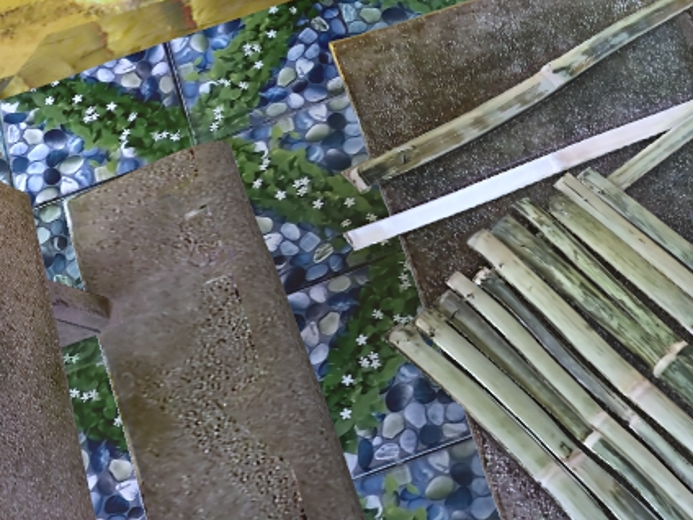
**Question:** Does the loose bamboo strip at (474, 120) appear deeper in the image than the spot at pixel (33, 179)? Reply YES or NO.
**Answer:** NO

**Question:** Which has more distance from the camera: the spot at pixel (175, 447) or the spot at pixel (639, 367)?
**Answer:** the spot at pixel (175, 447)

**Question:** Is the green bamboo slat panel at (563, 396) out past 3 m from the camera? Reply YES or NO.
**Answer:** NO

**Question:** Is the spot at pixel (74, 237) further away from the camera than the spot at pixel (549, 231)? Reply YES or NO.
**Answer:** YES

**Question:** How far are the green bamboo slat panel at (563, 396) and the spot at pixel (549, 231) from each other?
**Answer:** 0.24 m

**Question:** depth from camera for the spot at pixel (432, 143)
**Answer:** 1.81 m

